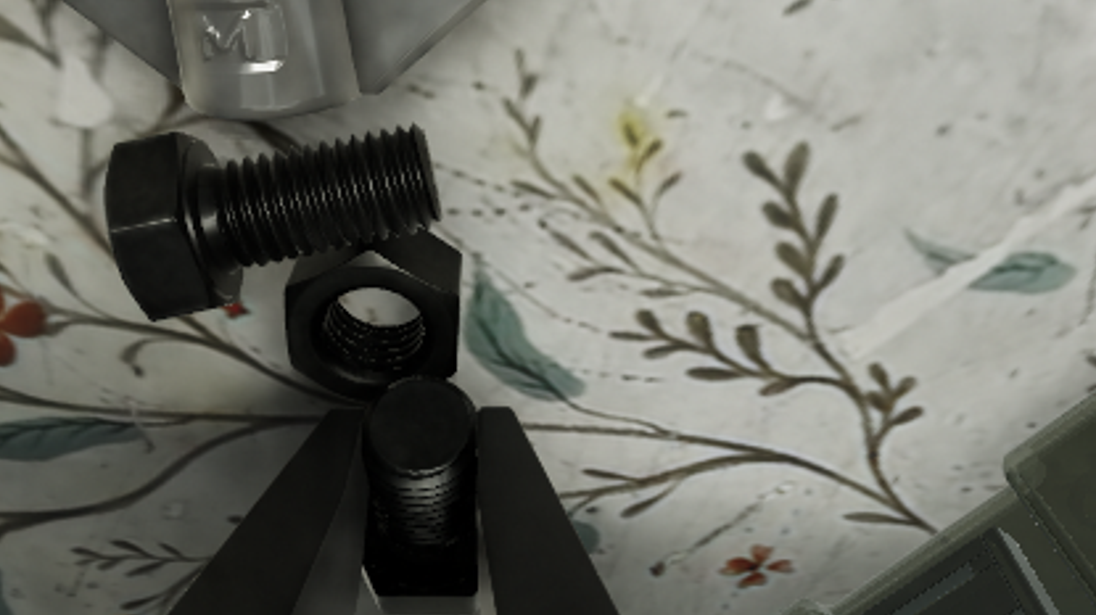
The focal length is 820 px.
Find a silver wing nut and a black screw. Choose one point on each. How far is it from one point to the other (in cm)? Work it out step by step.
Silver wing nut: at (349, 22), depth: about 7.8 cm
Black screw: at (149, 201), depth: about 8.4 cm
Difference across the image: about 2.7 cm
Depth difference = 8.4 - 7.8 = 0.6 cm
Distance = sqrt(difference across the image^2 + depth difference^2) = sqrt(2.7^2 + 0.6^2) = 2.8 cm
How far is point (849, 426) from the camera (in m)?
0.123
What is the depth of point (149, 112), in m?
0.099
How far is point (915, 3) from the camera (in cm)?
9.2
